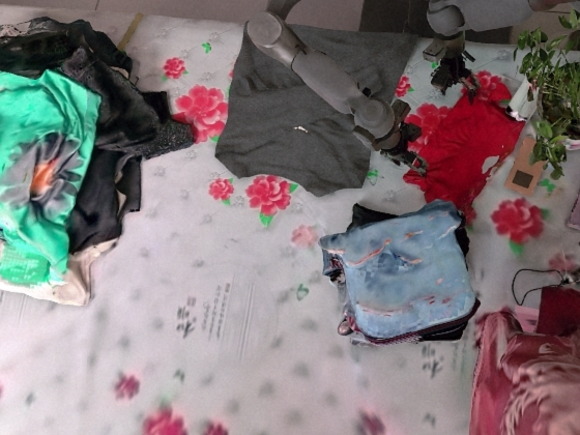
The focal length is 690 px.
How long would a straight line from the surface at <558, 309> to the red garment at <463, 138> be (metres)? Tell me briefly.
About 0.56m, straight-line.

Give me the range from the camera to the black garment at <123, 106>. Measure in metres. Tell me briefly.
2.11m.

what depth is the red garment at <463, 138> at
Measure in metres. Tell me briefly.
The depth is 1.93m.

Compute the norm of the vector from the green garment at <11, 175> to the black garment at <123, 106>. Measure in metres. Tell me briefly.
~0.39m

